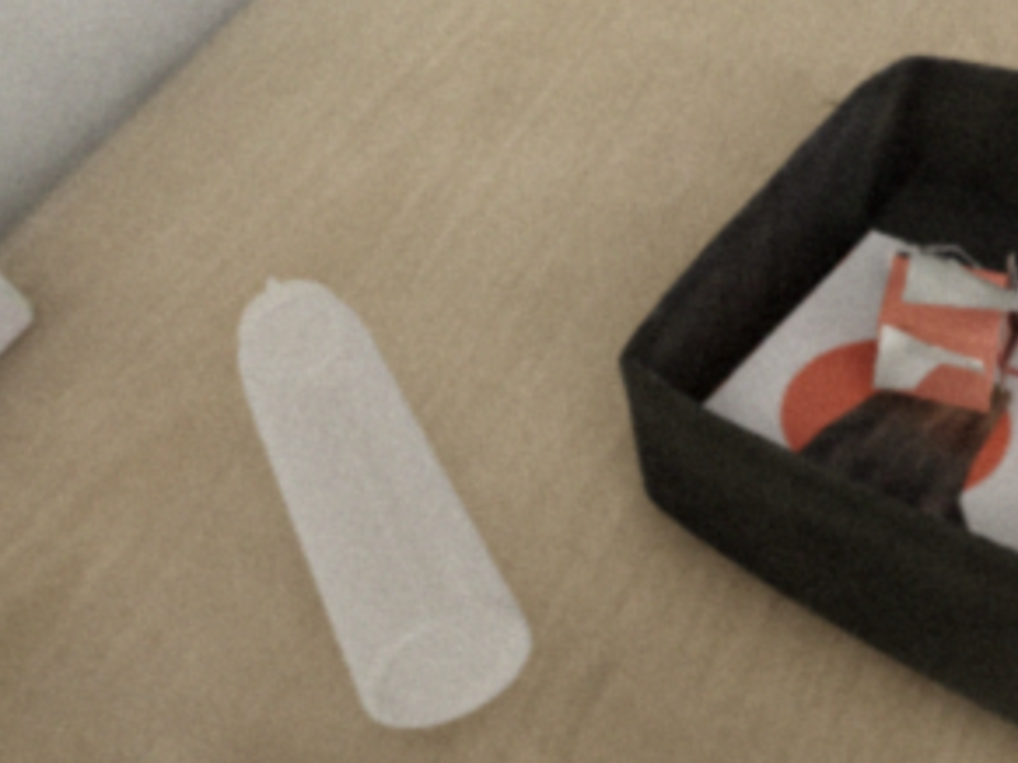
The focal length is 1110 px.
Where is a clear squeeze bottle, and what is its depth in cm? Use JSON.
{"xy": [421, 663], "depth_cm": 30.4}
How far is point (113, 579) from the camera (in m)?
0.397
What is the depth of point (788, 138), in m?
0.458
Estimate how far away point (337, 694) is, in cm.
34.0
